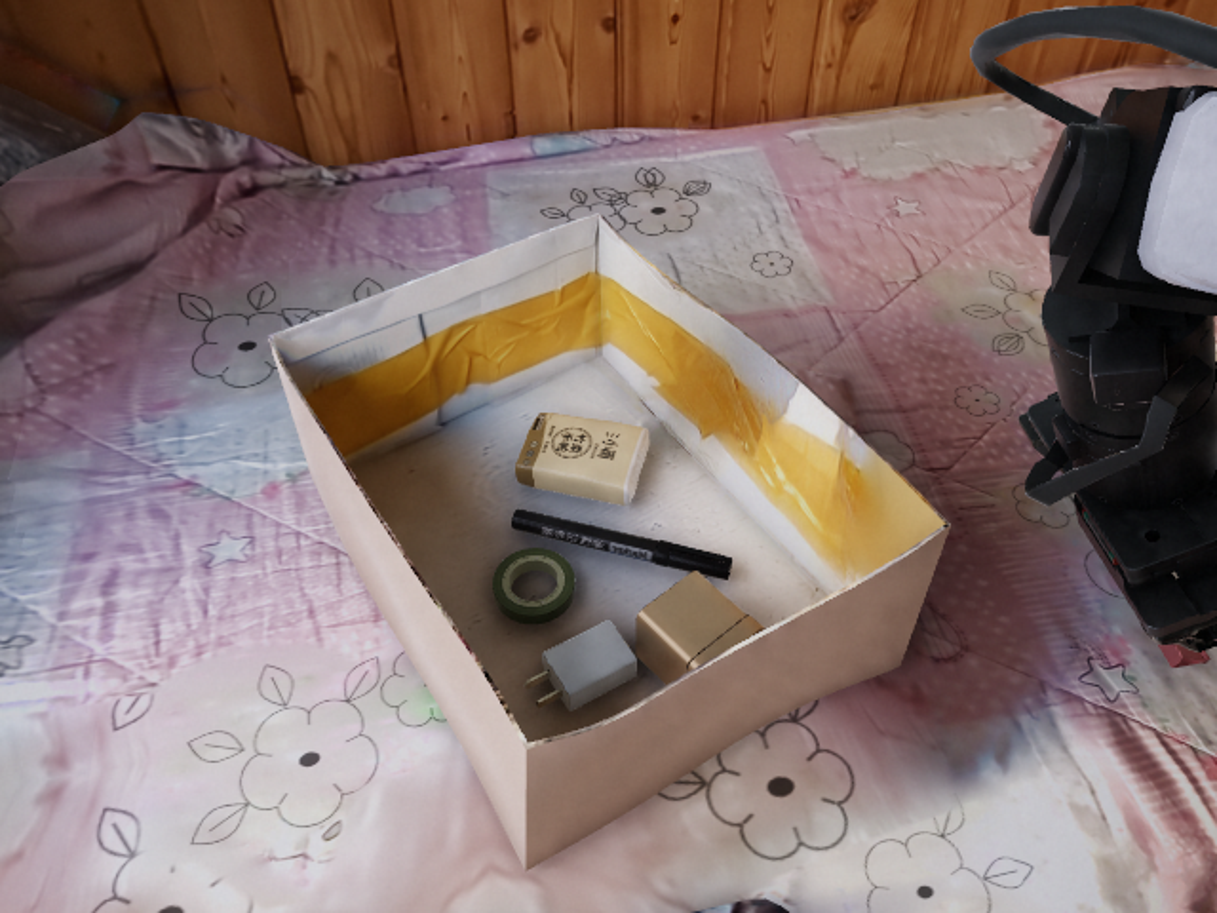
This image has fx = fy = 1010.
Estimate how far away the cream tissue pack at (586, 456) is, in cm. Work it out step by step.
Physical size ≈ 7.6 cm
Opposite edges: (523, 444), (640, 468)
Size in the image = √((640 - 523)² + (468 - 444)²) = 119 px
Depth = focal length × physical size / size in the image = 1010 × 7.6 / 119 = 64.5 cm
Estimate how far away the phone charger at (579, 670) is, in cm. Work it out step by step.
Physical size ≈ 3.3 cm
Opposite edges: (564, 642), (593, 697)
Size in the image = √((593 - 564)² + (697 - 642)²) = 62 px
Depth = focal length × physical size / size in the image = 1010 × 3.3 / 62 = 53.8 cm
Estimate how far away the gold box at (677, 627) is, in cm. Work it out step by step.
Physical size ≈ 6.0 cm
Opposite edges: (640, 661), (718, 590)
Size in the image = √((718 - 640)² + (661 - 590)²) = 105 px
Depth = focal length × physical size / size in the image = 1010 × 6.0 / 105 = 57.7 cm
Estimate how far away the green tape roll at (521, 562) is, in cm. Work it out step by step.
Physical size ≈ 4.8 cm
Opposite edges: (492, 585), (576, 585)
Size in the image = 576 - 492 = 84 px
Depth = focal length × physical size / size in the image = 1010 × 4.8 / 84 = 57.7 cm
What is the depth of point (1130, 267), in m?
0.308
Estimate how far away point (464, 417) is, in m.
0.692
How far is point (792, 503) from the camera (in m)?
0.590
